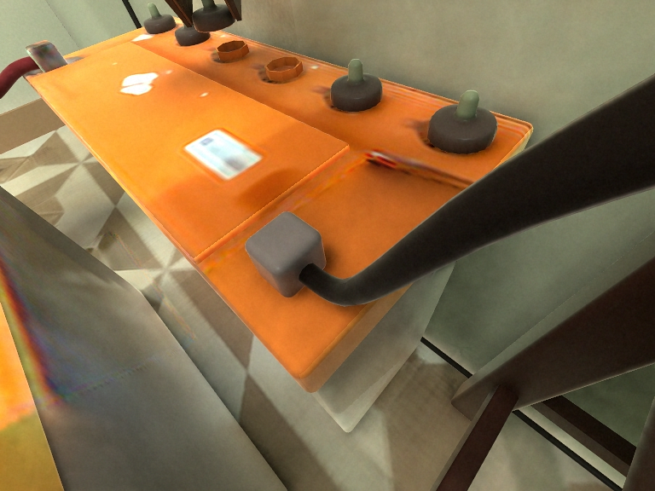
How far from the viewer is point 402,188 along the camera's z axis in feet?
0.48

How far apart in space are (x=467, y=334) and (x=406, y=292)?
24.9cm

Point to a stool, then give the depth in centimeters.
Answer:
(611, 304), 14.6 centimeters

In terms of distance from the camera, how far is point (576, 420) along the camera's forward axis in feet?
0.83

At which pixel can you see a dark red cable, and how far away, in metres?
(16,71), 0.296 metres

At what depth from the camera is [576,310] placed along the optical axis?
0.17 metres

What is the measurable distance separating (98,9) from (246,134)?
0.72 meters

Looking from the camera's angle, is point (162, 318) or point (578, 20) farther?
point (162, 318)

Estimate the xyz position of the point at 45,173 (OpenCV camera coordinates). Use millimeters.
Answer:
(-869, -222, 893)

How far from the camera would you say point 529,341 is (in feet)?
0.74

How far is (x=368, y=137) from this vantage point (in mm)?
174

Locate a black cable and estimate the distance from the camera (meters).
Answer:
(489, 205), 0.036 meters

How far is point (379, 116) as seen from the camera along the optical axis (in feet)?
0.61

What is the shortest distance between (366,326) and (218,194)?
0.325ft

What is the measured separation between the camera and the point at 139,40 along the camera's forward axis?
1.090ft

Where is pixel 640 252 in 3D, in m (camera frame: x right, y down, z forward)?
(0.152, 0.004, 0.140)

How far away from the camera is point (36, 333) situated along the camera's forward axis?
0.19m

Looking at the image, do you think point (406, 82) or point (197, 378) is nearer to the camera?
point (406, 82)

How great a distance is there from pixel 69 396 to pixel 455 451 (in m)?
0.30

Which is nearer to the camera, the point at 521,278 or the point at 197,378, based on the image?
the point at 521,278
